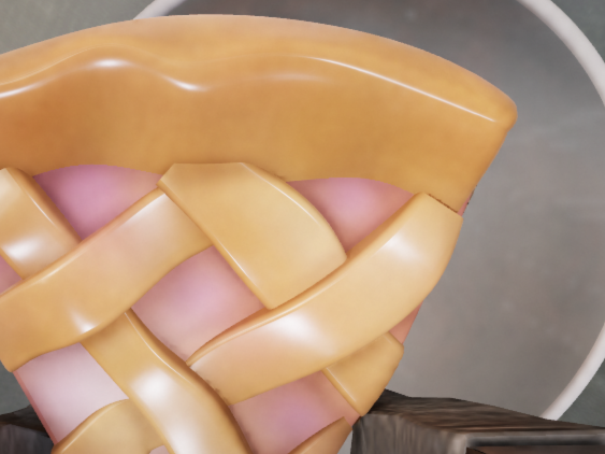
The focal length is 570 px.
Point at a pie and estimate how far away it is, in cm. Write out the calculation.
Pixel: (318, 214)
Opposite edges: (16, 379), (506, 93)
Apparent size = sqrt((506 - 16)**2 + (379 - 93)**2) = 567 px
True size ~ 5.2 cm
Distance = focal length * true size / apparent size = 570 * 5.2 / 567 = 5.2 cm
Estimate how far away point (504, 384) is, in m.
0.144
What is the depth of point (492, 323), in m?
0.160
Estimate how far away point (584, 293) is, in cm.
13.1
